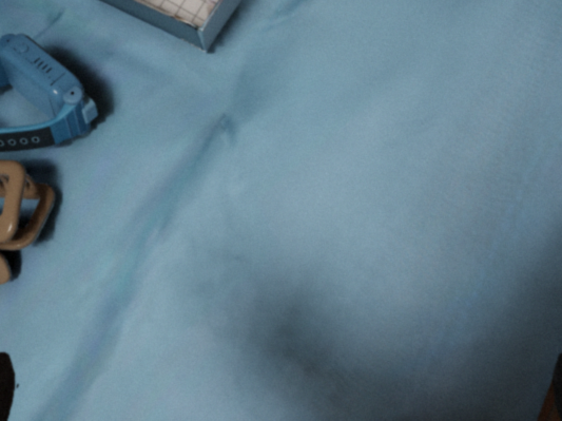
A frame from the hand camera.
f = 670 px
am i left of the light blue smartwatch at pixel (2, 60)
(yes/no) Answer: no
With respect to the gripper, is point (65, 119) located on the left or on the right? Answer: left
What distance along the pointing axis separates the jaws from point (65, 119) (mm)? Answer: 183
What is the distance between the camera and the light blue smartwatch at pixel (2, 60) (mm)? Answer: 320
How far off is point (233, 397) from the hand's fingertips (mm)? Answer: 168
Which direction, left or right, aligns the end effector with point (111, 318)? Answer: left
